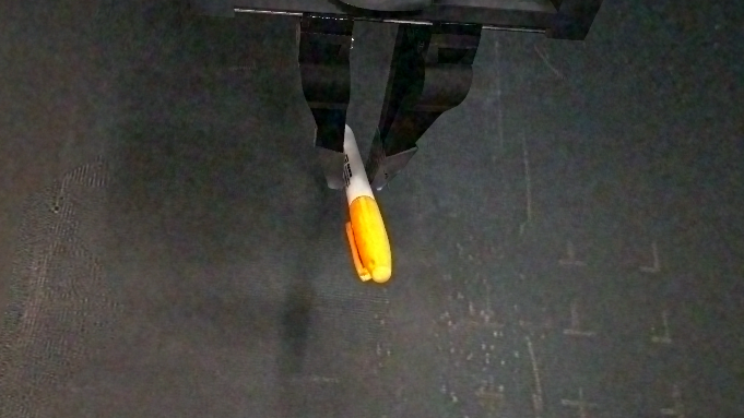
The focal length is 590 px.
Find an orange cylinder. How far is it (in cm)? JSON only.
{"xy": [372, 226], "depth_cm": 24.7}
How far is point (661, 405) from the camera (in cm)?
32.2
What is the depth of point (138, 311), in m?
0.336
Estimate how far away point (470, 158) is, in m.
0.372
